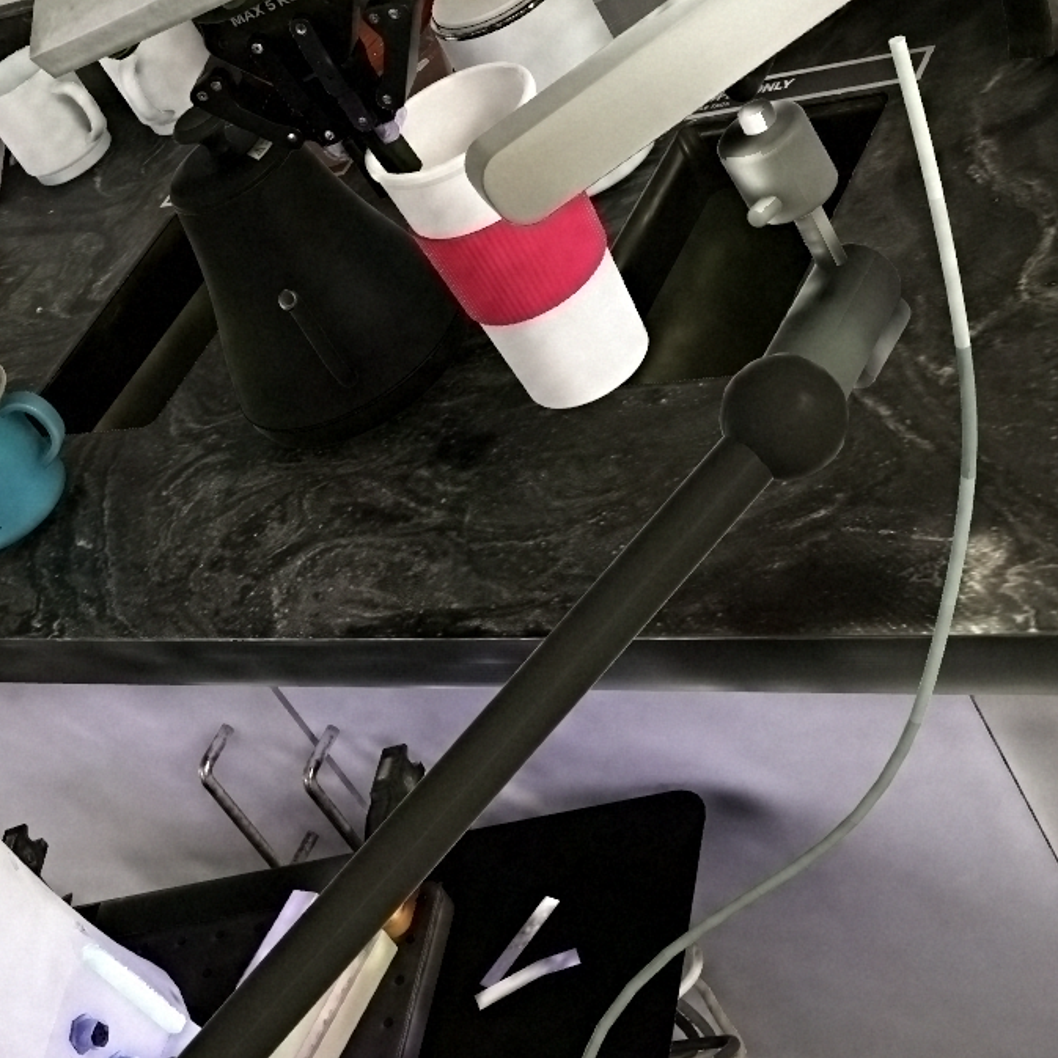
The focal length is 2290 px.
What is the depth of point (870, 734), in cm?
108.5
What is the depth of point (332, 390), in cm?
130.5
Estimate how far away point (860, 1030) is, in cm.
129.1
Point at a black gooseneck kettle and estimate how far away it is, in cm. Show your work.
Pixel: (316, 253)
Opposite edges: (264, 176), (383, 422)
Size in pixels = sqrt((383 - 264)^2 + (422 - 176)^2) = 273 px
True size ≈ 15.7 cm
Depth = focal length * true size / size in pixels = 2290 * 15.7 / 273 = 131.7 cm
